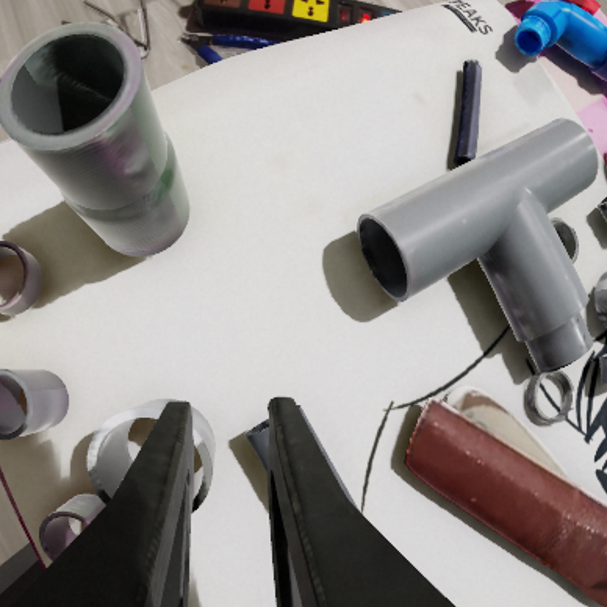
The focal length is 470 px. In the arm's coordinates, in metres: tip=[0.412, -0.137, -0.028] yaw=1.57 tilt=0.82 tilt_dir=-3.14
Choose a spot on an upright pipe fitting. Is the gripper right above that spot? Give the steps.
Upright pipe fitting: at (119, 140)
Going straight down, the gripper lands at: (232, 396)
Offset right in the picture ≈ -0.024 m
Offset up in the picture ≈ 0.058 m
Picture right, in the arm's axes = (cos(yaw), sin(yaw)) = (cos(1.57), sin(1.57)) = (0.001, 1.000)
Picture up, in the arm's axes = (-sin(yaw), cos(yaw)) = (-1.000, 0.001)
Move = offset right × picture right + offset up × picture up = -0.024 × (0.001, 1.000) + 0.058 × (-1.000, 0.001) = (-0.058, -0.024) m
Goal = tip + move = (0.412, -0.137) + (-0.058, -0.024) = (0.354, -0.161) m
Length of the move = √((-0.058)² + (-0.024)²) = 0.063 m
Lined up (within 0.02 m)? 0.063 ≥ 0.02, so no
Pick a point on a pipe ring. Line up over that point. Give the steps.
Pipe ring: at (28, 262)
Going straight down, the gripper lands at: (232, 396)
Offset right in the picture ≈ -0.075 m
Offset up in the picture ≈ 0.046 m
Picture right, in the arm's axes = (cos(yaw), sin(yaw)) = (cos(1.57), sin(1.57)) = (0.001, 1.000)
Picture up, in the arm's axes = (-sin(yaw), cos(yaw)) = (-1.000, 0.001)
Move = offset right × picture right + offset up × picture up = -0.075 × (0.001, 1.000) + 0.046 × (-1.000, 0.001) = (-0.046, -0.075) m
Goal = tip + move = (0.412, -0.137) + (-0.046, -0.075) = (0.366, -0.212) m
Length of the move = √((-0.046)² + (-0.075)²) = 0.088 m
Lined up to begin with (within 0.02 m)? 0.088 ≥ 0.02, so no
